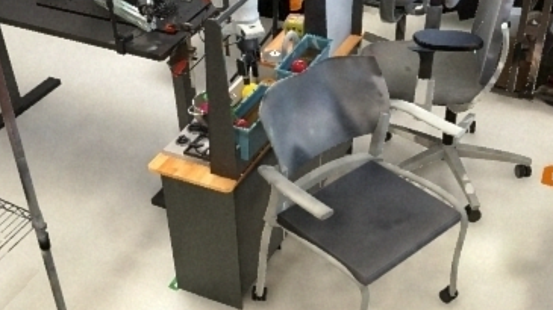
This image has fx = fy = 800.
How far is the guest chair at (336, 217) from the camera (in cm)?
255.8
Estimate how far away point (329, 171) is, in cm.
268.7
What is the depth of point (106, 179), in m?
3.378
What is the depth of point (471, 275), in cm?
292.4
